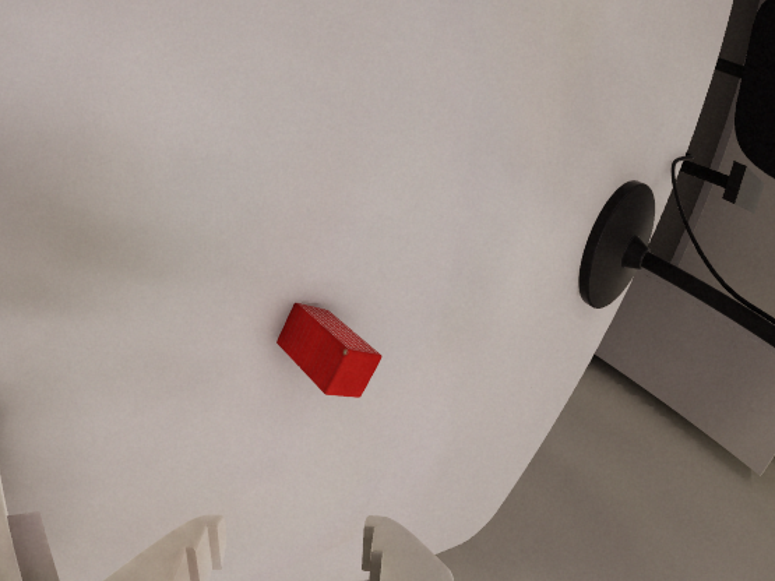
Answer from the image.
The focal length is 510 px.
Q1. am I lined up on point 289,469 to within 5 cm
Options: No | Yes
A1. No

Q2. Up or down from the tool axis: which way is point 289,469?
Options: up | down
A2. down

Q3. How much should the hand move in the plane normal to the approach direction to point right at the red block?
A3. 0.1 cm right, 1.5 cm up

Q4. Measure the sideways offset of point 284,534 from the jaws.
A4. 1.6 cm left

